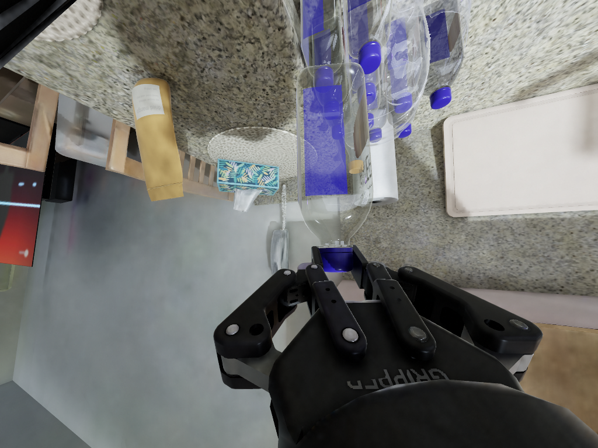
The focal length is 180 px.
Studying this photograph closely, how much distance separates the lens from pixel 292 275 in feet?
0.372

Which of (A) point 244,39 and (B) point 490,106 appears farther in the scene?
(B) point 490,106

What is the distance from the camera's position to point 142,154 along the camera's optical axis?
0.368 metres

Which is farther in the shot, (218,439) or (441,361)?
(218,439)

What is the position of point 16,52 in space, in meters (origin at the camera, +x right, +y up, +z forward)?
(-0.057, 0.034, 0.036)

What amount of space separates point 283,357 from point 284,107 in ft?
1.559

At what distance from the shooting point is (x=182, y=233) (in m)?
1.197

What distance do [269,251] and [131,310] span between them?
50.20 inches

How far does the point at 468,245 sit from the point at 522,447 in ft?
2.639

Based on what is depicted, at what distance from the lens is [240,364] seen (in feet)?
0.233

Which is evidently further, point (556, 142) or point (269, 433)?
point (269, 433)

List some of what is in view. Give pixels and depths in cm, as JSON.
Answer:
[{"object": "wooden chair", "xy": [27, 156], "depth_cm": 50.1}, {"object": "cutting board", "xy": [543, 142], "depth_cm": 53.5}, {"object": "tissue box", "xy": [237, 179], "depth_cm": 66.5}, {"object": "water bottle", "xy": [363, 20], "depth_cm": 23.5}, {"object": "placemat", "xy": [236, 143], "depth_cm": 55.5}]

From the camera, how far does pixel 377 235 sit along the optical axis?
2.371ft

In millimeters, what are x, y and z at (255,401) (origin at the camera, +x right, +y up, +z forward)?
(-216, -881, 883)

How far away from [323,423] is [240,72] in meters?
0.449

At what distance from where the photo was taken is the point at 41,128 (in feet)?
1.696

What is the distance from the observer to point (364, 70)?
25.8 centimetres

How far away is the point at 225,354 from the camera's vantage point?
0.071m
